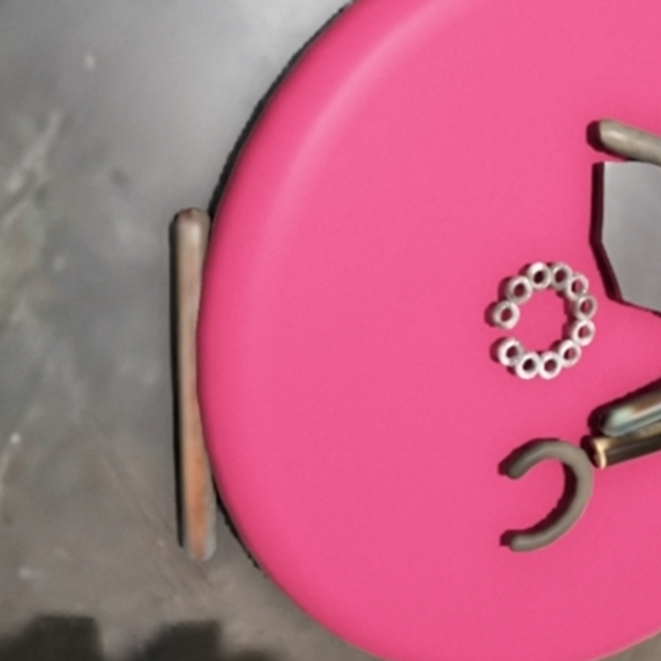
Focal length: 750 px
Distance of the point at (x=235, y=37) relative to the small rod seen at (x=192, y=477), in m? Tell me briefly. Around 0.061 meters.
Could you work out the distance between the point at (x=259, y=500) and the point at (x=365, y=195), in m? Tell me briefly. They're about 0.043 meters apart.
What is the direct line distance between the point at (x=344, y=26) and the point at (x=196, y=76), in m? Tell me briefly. I get 0.021 meters.
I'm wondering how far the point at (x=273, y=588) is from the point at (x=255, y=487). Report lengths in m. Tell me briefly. 0.026 meters
